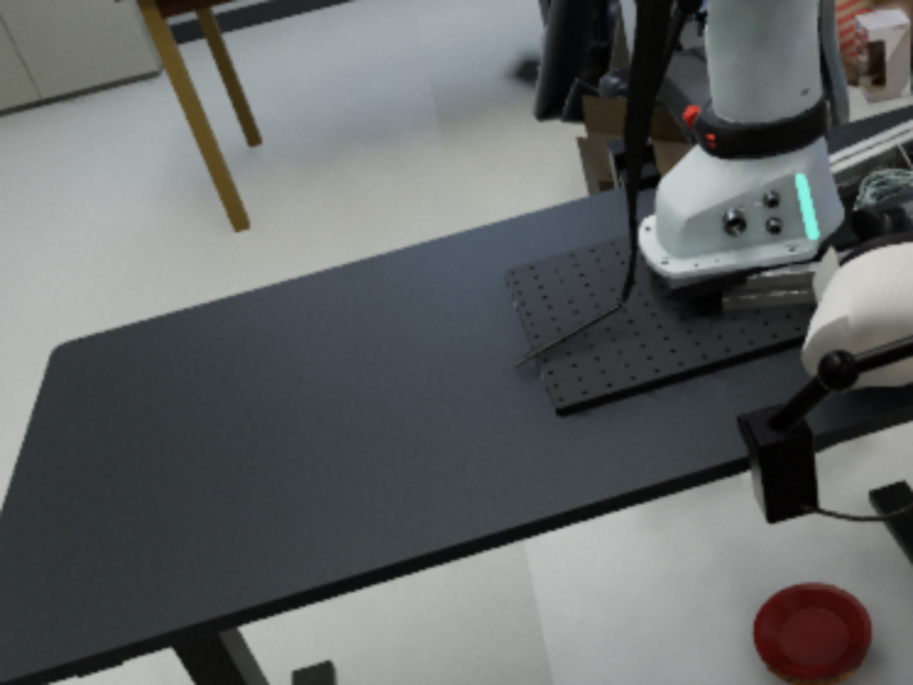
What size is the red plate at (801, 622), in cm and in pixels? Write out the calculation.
Physical size ≈ 17.3 cm
Edges: (754, 631), (871, 631)
Apparent size = 871 − 754 = 117 px
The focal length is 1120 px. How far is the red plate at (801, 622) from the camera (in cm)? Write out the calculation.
Depth = focal length × physical size / apparent size = 1120 × 17.3 / 117 = 165.6 cm
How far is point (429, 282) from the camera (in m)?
1.386
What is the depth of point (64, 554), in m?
1.089
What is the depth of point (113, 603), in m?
1.018
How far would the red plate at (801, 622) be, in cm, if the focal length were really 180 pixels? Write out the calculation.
Depth = focal length × physical size / apparent size = 180 × 17.3 / 117 = 26.6 cm
